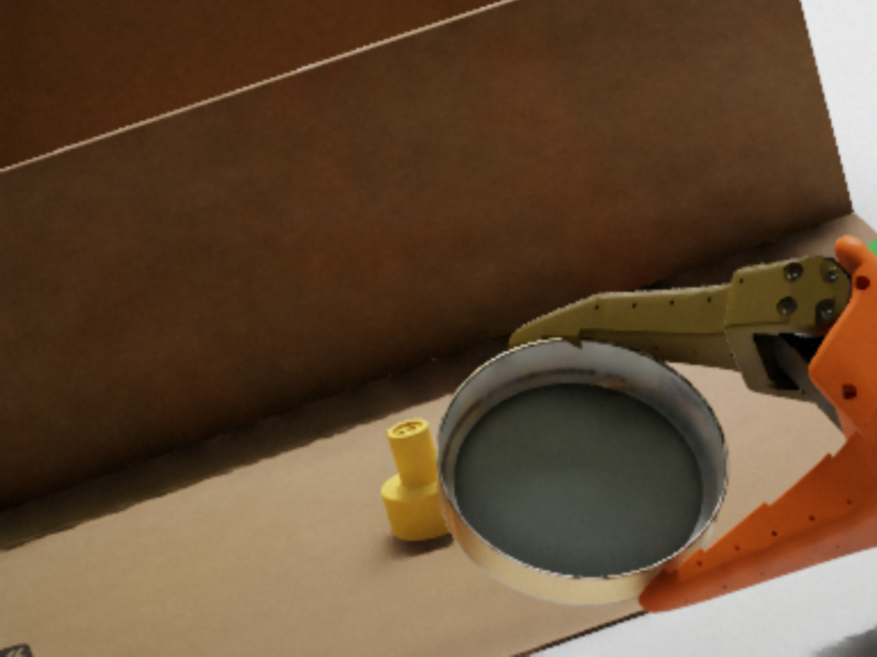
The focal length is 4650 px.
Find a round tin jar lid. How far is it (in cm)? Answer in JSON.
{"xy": [567, 423], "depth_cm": 119.7}
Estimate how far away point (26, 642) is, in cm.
132.1
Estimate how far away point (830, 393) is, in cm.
115.7
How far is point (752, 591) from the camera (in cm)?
123.7
